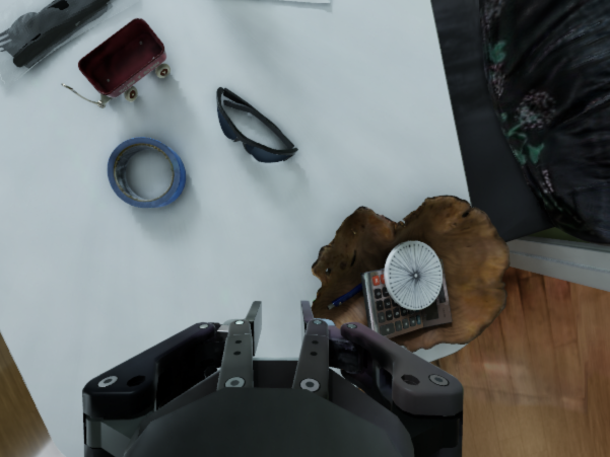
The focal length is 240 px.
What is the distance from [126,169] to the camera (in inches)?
12.55

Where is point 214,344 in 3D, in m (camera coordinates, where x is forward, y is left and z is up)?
(0.121, 0.049, -0.060)

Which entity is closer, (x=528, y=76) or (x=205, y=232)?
(x=205, y=232)

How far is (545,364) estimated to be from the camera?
1.403 metres

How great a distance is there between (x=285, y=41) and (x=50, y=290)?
505mm

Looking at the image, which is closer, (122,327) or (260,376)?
(260,376)

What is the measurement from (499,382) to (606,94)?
4.752ft

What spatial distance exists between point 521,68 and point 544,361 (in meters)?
1.552

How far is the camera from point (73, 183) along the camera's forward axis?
1.011ft

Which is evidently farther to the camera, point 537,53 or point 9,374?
point 9,374

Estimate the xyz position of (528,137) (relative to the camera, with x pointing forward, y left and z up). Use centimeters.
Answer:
(64.1, -55.5, 23.4)

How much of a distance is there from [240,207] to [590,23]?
2.565 feet

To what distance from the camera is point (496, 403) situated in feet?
4.553

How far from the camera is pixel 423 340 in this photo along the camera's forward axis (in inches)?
15.31

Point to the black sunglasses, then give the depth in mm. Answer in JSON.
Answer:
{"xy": [251, 145], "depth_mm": 312}

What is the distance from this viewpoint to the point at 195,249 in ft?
1.147

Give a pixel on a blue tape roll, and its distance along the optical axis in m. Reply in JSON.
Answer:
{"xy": [126, 194], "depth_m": 0.300}

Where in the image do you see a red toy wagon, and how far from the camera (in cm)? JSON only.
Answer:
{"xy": [125, 66], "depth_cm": 28.2}

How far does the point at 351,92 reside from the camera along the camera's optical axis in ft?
1.195

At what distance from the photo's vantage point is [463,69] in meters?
0.617
